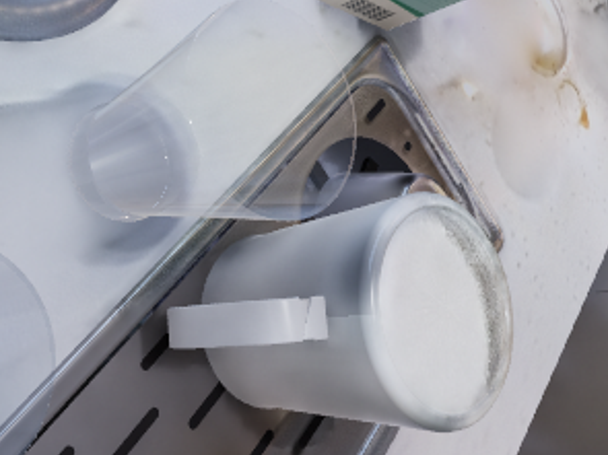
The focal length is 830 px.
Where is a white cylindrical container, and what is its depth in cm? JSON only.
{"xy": [425, 359], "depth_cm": 30.9}
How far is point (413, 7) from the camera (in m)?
0.477
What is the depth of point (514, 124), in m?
0.578
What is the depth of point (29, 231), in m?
0.335
